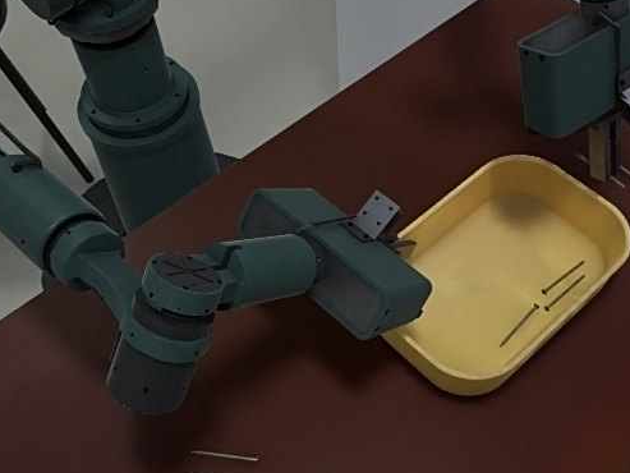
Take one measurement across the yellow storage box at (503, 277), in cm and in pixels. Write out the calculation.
Actual size ≈ 16.9 cm
Edge pixels: (434, 204), (556, 332)
Size in the image = √((556 - 434)² + (332 - 204)²) = 177 px
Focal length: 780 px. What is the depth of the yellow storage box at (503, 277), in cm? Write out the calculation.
Depth = focal length · actual size / size in the image = 780 · 16.9 / 177 = 74.5 cm
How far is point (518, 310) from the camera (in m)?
0.75
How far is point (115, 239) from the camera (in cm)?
55.8
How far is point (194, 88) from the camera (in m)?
1.02
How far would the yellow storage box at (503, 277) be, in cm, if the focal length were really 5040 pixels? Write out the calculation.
Depth = focal length · actual size / size in the image = 5040 · 16.9 / 177 = 481.2 cm
